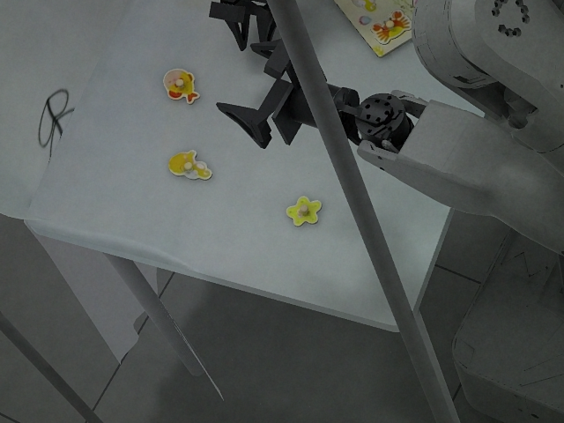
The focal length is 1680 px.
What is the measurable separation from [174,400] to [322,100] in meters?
1.81

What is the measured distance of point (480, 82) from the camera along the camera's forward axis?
1733mm

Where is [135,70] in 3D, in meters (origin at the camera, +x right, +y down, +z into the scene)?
(-0.221, -0.213, 2.527)

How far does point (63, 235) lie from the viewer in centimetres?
242.6

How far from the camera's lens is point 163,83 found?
2.50 m

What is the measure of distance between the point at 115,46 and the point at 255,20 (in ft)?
0.71

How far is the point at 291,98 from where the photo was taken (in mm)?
2068

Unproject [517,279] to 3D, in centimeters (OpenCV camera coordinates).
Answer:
(39.0, 11.3, 277.6)

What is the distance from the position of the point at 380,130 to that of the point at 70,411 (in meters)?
1.32

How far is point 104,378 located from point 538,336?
33.98 inches

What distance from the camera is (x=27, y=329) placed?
10.561ft

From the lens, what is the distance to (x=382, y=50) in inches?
96.07

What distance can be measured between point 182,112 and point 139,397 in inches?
31.74

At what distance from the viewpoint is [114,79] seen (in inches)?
99.49

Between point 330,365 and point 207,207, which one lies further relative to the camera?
point 330,365

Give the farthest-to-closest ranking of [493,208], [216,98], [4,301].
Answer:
1. [4,301]
2. [216,98]
3. [493,208]

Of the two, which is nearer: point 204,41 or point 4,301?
point 204,41

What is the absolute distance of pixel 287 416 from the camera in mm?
3025

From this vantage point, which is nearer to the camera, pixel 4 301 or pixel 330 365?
pixel 330 365

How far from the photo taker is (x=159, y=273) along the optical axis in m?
3.21

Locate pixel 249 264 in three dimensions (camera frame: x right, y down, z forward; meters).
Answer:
(-0.045, 0.074, 2.339)

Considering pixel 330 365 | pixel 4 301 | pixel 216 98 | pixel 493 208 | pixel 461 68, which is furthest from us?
pixel 4 301

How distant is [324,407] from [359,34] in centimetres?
82.3
